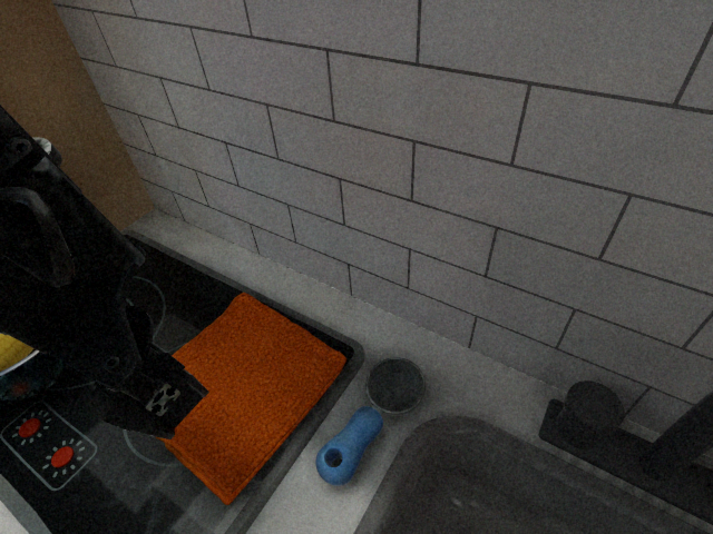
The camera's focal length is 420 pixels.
camera-nearest of the orange cloth at (255, 399) and the surface at (21, 310) ... The surface at (21, 310).
the surface at (302, 46)/the blue-handled scoop at (392, 381) closer to camera ... The surface at (302, 46).
distance from camera to the surface at (70, 15) ... 30.4 cm.
the surface at (109, 498) range from camera ... 23.7 cm.
distance from the surface at (445, 422) to the orange cloth at (255, 399) ... 11.8 cm.
